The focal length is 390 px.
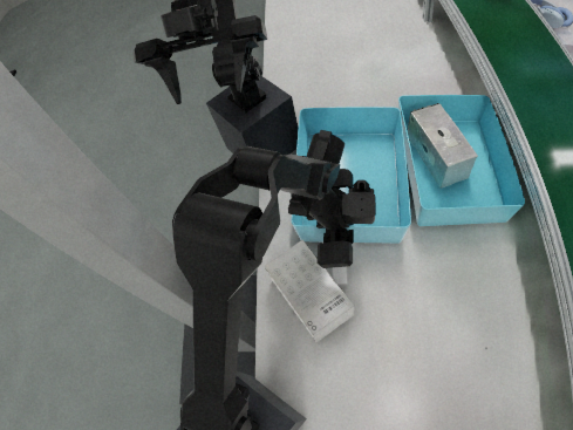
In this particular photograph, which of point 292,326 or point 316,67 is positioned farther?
point 316,67

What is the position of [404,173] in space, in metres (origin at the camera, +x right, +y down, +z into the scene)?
(0.252, -0.090, 0.804)

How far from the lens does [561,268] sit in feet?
1.840

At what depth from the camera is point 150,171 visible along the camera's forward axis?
2032 millimetres

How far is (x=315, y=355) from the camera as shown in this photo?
2.411 feet

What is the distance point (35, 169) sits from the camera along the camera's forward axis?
390 mm

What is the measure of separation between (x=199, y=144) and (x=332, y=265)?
5.126 ft

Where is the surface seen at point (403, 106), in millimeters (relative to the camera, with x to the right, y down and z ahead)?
(291, -273, 916)

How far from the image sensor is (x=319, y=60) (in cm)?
112.5

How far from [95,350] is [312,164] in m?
1.590

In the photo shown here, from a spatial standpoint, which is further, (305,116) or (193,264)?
(305,116)

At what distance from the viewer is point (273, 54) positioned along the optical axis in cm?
116.9

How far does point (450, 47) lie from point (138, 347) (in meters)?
1.698

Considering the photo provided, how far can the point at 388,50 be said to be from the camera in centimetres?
110.7

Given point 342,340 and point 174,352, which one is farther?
point 174,352

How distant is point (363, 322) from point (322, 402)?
179 millimetres

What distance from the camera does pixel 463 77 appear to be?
1.019 meters
